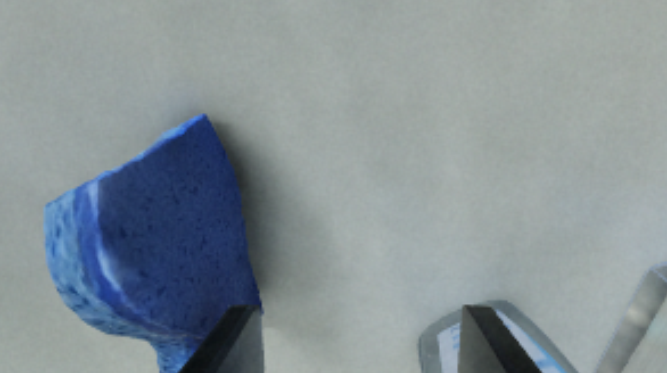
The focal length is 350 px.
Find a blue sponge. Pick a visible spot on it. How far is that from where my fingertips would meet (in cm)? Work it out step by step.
Where the fingertips would meet: pixel (359, 334), depth: about 9.5 cm
Blue sponge: pixel (176, 274), depth: about 10.7 cm
Ahead = object depth - fingertip depth = 10.7 - 9.5 = 1.2 cm
Right of the fingertips: about -5.6 cm
Down from the fingertips: about -1.4 cm
Total distance = sqrt(ahead^2 + right^2 + down^2) = sqrt(1.2^2 + (-5.6)^2 + (-1.4)^2) = 5.9 cm
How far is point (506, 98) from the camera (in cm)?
16.4
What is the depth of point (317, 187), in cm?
16.8
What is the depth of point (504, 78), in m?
0.159
